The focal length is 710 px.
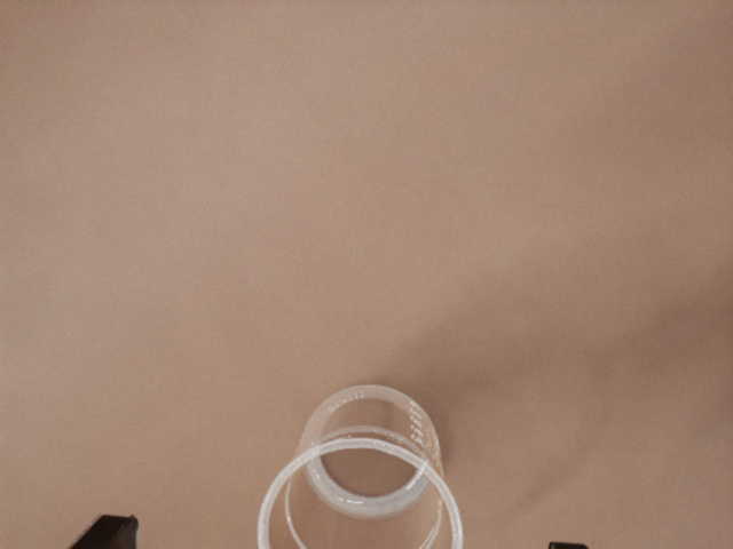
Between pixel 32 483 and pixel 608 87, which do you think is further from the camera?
pixel 32 483

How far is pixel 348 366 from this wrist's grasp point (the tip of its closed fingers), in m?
0.074

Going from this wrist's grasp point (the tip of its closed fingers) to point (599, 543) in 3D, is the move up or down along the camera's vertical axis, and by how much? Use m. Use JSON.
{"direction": "down", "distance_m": 0.025}

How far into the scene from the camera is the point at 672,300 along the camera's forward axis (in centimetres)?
21.7

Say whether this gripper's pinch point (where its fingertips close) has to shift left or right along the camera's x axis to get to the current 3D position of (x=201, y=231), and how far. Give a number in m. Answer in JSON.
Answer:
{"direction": "left", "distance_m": 0.049}

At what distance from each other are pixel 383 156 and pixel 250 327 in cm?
6.8

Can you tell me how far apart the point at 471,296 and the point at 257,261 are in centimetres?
6.8

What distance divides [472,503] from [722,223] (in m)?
0.116

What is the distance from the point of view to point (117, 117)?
0.219m

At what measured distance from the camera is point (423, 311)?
22.1 centimetres

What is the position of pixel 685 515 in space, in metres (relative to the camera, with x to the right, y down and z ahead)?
(0.101, 0.077, 0.225)

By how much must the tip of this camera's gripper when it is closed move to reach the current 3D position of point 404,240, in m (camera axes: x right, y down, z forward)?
(0.015, -0.072, 0.061)

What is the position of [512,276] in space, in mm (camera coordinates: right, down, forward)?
(45, 1, 218)

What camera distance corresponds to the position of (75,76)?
0.715ft

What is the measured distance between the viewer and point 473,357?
222mm

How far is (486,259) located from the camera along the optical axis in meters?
0.218

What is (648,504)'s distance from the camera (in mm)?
225

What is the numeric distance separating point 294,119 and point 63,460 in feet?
0.443

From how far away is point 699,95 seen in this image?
0.687 feet

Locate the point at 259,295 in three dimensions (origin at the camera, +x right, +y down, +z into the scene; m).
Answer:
(-0.034, 0.007, 0.223)

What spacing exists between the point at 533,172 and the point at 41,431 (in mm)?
179

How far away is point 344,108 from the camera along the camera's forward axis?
0.215 meters

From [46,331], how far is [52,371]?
0.013 meters

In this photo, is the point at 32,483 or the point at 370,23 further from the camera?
the point at 32,483
